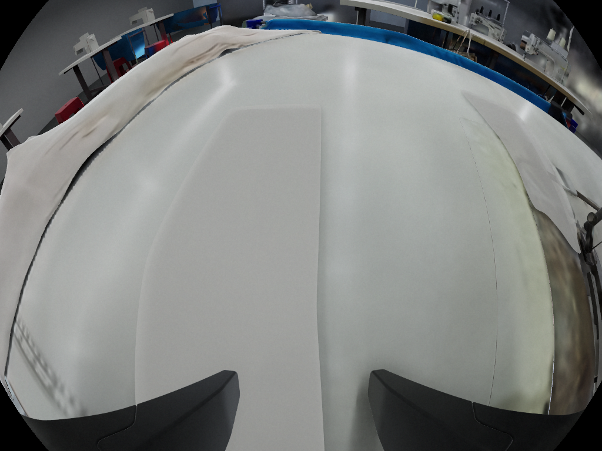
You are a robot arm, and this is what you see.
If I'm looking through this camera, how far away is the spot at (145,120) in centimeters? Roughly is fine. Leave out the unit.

15

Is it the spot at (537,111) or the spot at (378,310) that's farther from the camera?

spot at (537,111)

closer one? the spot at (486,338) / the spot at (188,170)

spot at (486,338)

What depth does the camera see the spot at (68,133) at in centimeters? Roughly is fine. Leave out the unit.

12

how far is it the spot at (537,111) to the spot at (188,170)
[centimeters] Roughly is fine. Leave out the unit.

49

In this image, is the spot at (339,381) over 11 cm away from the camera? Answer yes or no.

No.

